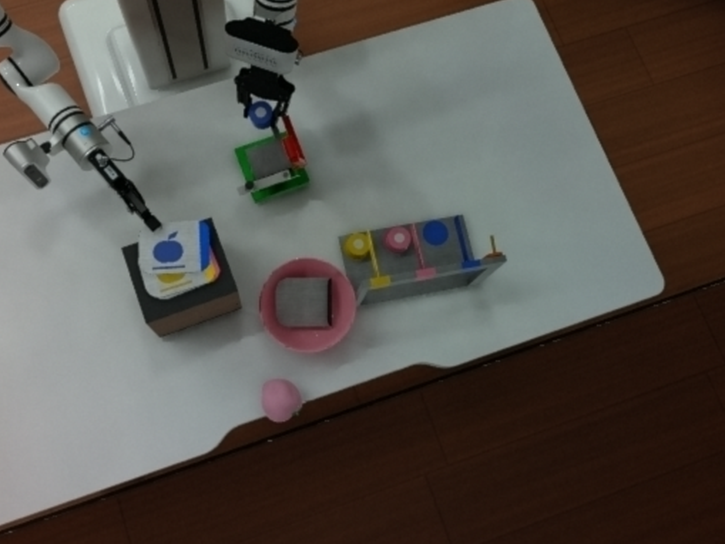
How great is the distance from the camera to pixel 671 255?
2125mm

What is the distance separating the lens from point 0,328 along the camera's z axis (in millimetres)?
1160

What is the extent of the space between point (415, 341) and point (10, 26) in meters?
0.782

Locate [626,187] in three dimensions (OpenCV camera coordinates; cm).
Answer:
(73.7, -23.9, 215.9)

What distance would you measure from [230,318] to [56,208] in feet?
1.137

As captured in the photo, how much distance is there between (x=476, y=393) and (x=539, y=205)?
788mm

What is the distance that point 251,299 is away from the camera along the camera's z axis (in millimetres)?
1217

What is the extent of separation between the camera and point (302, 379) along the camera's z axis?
1196 mm

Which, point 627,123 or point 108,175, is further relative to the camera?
point 627,123

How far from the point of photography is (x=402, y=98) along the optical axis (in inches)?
52.45

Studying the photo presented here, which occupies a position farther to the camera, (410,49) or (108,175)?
(410,49)

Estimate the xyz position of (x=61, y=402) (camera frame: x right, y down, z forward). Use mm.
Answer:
(-469, 204, 1145)

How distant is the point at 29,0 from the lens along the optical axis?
2.097m

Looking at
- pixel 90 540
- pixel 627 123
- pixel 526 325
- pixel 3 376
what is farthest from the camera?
pixel 627 123

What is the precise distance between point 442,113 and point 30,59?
68.6 centimetres

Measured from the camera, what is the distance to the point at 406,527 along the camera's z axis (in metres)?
1.874

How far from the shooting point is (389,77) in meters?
1.340
